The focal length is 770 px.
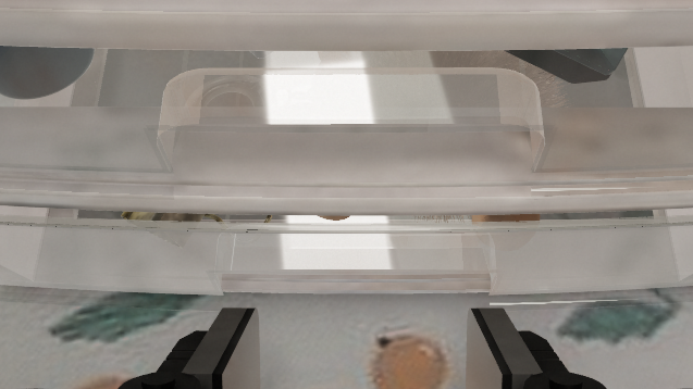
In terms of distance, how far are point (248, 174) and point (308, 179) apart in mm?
13

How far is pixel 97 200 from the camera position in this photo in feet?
0.545

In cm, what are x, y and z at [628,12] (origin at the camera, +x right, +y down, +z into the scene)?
(3.8, -2.5, 10.3)

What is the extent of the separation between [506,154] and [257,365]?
0.068 m

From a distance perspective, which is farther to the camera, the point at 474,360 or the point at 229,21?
the point at 474,360

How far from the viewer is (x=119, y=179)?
0.534ft

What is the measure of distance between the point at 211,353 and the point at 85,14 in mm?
59

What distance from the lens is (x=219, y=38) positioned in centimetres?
10.9

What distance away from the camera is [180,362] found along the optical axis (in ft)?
0.449

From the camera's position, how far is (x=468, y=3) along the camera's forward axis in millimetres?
103

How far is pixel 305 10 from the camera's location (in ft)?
0.340

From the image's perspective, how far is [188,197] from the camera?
16.2 centimetres

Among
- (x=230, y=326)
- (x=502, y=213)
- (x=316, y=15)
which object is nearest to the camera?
(x=316, y=15)

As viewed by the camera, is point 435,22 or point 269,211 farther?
point 269,211

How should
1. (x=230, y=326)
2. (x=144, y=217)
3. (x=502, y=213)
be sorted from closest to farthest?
(x=230, y=326)
(x=502, y=213)
(x=144, y=217)

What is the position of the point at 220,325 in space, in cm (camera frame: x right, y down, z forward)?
(-2.4, 2.5, 14.4)

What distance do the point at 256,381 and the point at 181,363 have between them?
2.3cm

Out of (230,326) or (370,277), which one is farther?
(370,277)

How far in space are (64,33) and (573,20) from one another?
7.2 centimetres

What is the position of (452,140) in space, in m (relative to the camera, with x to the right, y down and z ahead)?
(0.023, -0.012, 0.164)

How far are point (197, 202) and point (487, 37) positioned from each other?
0.080 m

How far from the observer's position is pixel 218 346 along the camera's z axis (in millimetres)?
134

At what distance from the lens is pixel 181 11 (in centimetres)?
10.4
